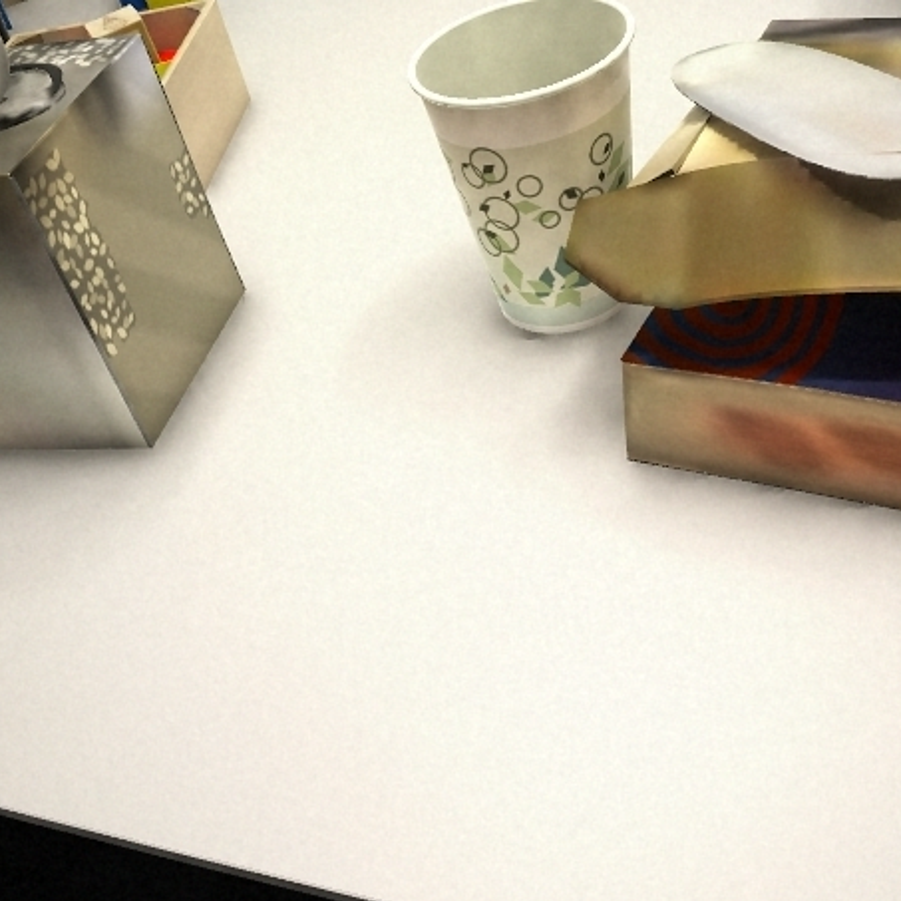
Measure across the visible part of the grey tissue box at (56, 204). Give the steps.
Actual size ≈ 16.8 cm
Edge pixels: (56, 42), (56, 449)
Size in pixels = 449 − 42 = 407 px
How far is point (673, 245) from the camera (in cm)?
39.7
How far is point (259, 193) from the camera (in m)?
0.67
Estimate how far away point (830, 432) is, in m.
0.40
